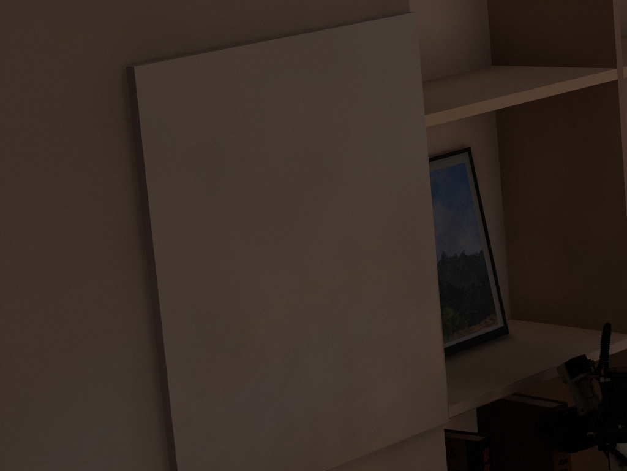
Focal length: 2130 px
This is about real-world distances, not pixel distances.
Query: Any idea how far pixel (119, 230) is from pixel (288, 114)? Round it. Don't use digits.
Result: Thirty-three centimetres.
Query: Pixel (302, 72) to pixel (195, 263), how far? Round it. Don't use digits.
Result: Thirty-two centimetres.
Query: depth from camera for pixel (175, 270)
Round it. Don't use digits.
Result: Two hundred eighty-two centimetres.
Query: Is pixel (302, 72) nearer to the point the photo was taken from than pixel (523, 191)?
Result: Yes.
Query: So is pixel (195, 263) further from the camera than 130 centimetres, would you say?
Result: Yes.
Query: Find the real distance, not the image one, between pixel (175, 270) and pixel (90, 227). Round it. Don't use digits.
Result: Fifteen centimetres.
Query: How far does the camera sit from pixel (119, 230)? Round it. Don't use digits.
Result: Two hundred seventy-seven centimetres.
